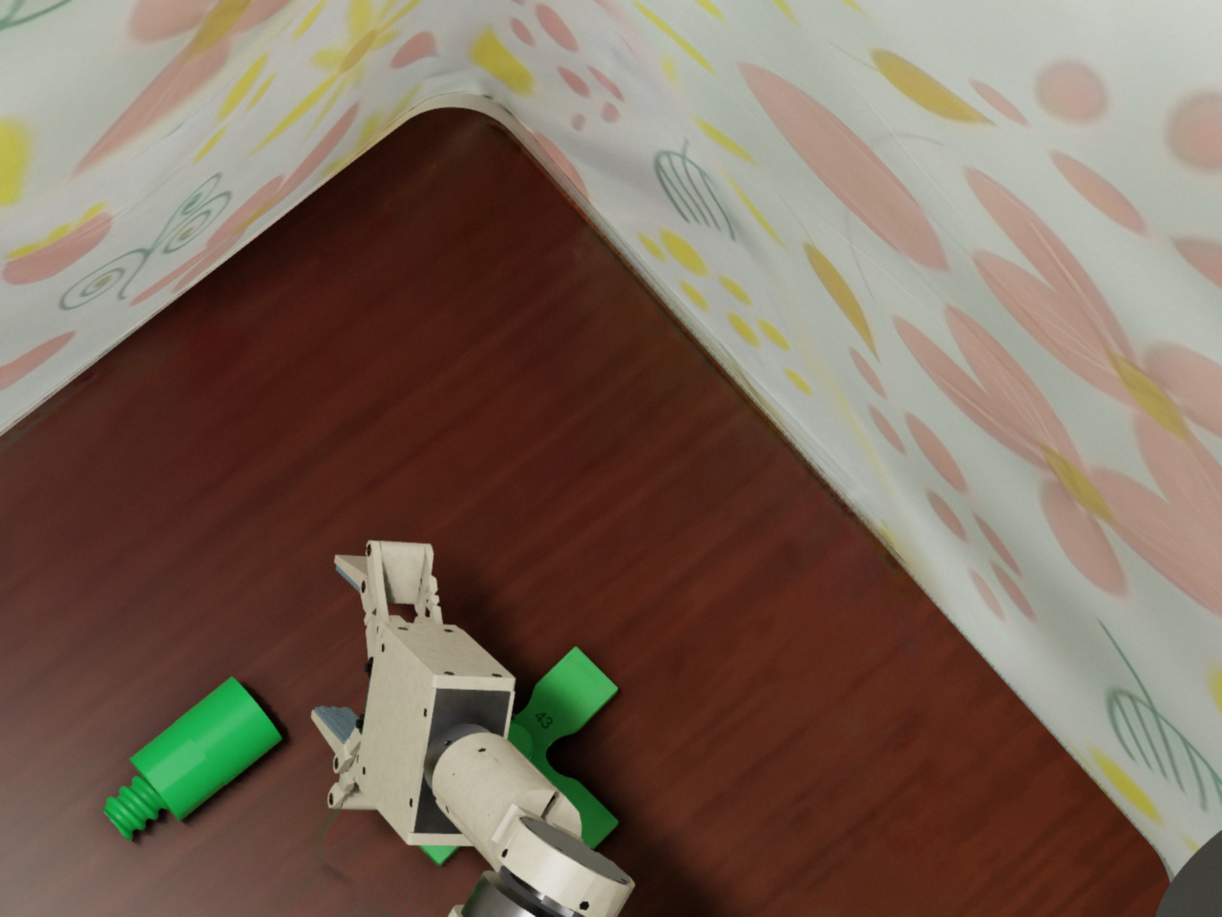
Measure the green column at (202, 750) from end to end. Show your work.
True span ≈ 9.5 cm
Edge pixels: (113, 823), (259, 705)
Span in pixels = √((259 − 113)² + (823 − 705)²) = 188 px
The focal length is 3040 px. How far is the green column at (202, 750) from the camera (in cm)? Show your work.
Depth = focal length × true span / span in pixels = 3040 × 9.5 / 188 = 153.6 cm
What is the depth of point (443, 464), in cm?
163.9
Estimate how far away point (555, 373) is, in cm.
165.7
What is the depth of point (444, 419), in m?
1.65
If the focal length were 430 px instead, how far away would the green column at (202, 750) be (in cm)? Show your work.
Depth = focal length × true span / span in pixels = 430 × 9.5 / 188 = 21.7 cm
